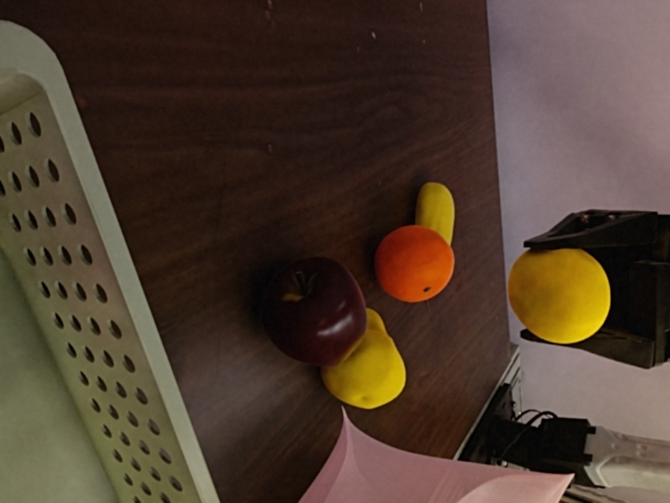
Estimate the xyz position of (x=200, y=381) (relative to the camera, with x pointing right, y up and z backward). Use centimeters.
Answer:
(-8.5, -8.2, -28.8)

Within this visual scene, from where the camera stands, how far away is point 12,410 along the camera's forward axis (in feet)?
0.67

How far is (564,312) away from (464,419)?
430 millimetres

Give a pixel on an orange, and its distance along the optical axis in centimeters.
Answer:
(419,249), 39.8 centimeters

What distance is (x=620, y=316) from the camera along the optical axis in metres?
0.34

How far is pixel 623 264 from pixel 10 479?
1.271ft

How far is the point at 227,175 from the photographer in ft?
0.98

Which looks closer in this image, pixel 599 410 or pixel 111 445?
pixel 111 445

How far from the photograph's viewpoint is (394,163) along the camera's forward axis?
0.47 meters

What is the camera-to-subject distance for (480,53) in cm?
64.5

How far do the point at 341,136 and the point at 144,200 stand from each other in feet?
0.63

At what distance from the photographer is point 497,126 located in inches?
30.12

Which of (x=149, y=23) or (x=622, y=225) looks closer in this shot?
(x=149, y=23)

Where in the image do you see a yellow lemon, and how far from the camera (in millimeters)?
(550, 291), 284 millimeters

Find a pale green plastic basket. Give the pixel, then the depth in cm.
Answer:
[39, 389], 21.3 cm

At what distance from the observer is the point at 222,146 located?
29.4cm

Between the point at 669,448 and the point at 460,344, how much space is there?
0.27 m

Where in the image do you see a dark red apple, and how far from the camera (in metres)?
(303, 326), 0.283 metres

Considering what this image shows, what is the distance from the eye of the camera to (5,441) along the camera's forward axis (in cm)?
20.3

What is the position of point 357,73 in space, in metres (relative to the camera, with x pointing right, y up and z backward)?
(0.020, 0.159, -0.409)

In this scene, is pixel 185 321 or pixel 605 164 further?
pixel 605 164
